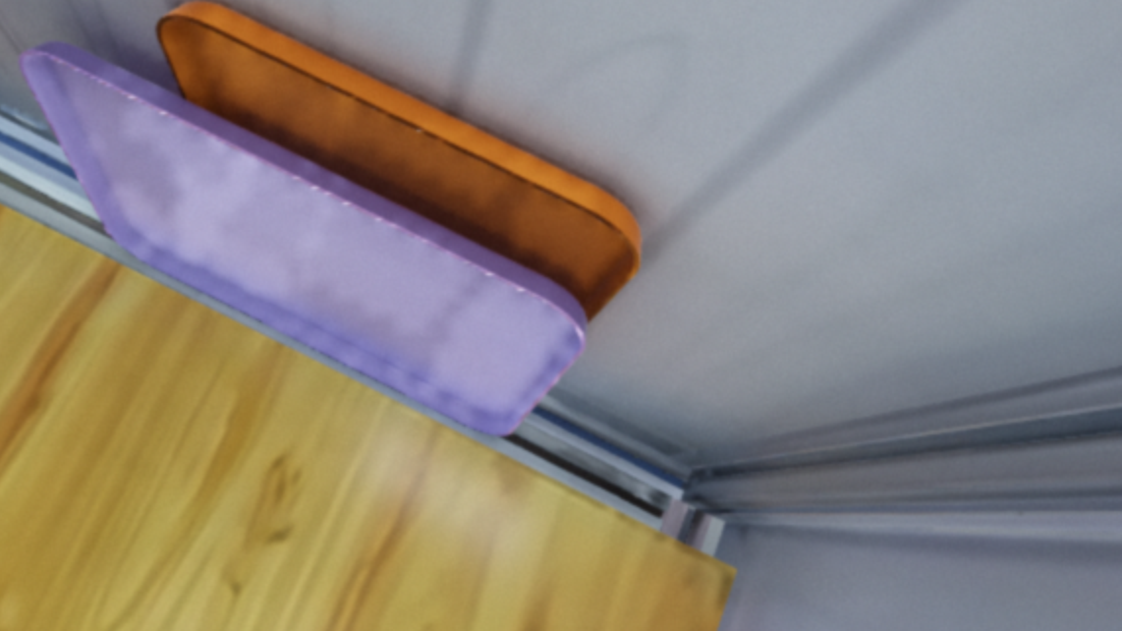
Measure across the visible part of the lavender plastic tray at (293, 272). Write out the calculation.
True span ≈ 30.7 cm
Opposite edges: (49, 123), (559, 378)
Apparent span = sqrt((559 - 49)^2 + (378 - 123)^2) = 570 px
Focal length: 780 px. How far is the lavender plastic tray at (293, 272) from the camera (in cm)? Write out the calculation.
Distance from the camera = focal length * true span / apparent span = 780 * 30.7 / 570 = 42.0 cm
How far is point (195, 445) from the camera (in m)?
0.488
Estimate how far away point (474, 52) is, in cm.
25.5
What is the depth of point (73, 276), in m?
0.512
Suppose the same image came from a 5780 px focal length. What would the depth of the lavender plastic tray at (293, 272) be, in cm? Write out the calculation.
Distance from the camera = focal length * true span / apparent span = 5780 * 30.7 / 570 = 311.3 cm
